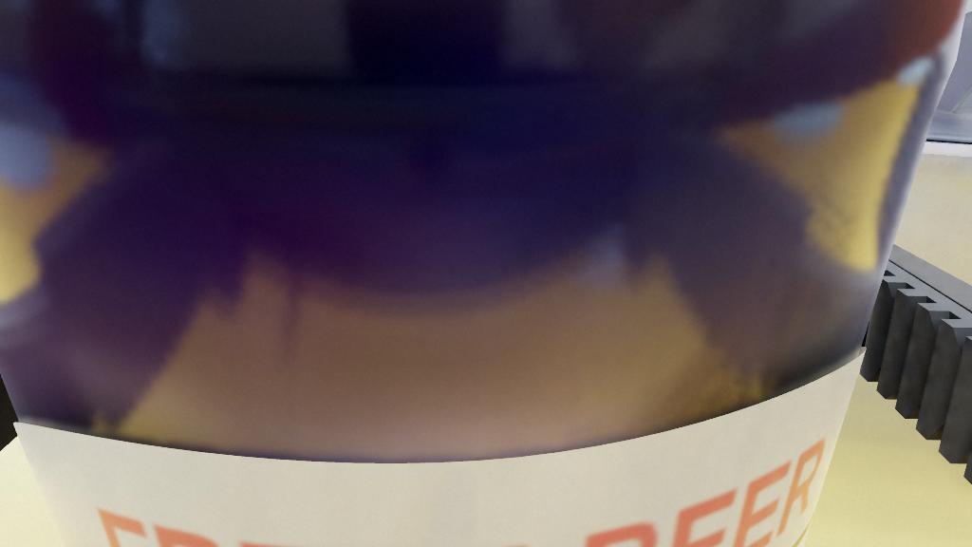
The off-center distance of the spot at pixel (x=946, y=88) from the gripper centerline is 11.1 centimeters to the right.
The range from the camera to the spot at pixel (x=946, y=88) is 17.7 centimeters.
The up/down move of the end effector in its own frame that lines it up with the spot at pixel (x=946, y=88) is 1.6 centimeters up.
